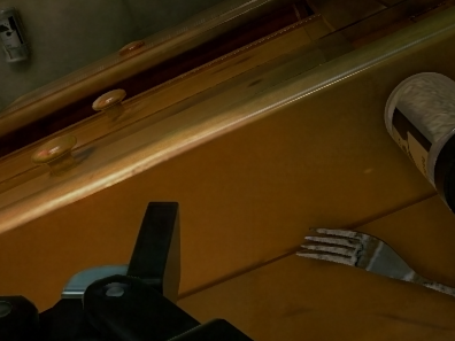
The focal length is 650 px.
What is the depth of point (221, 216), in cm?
37.2
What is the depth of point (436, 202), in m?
0.37
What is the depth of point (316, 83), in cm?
35.1
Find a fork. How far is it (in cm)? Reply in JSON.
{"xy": [384, 262], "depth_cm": 37.7}
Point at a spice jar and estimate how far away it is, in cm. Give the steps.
Location: (15, 40)
Endpoints: (2, 9), (21, 56)
Span in the image = sqrt((21 - 2)^2 + (56 - 9)^2) = 51 px
Actual span ≈ 8.7 cm
Depth = focal length * actual span / span in the image = 650 * 8.7 / 51 = 110.9 cm
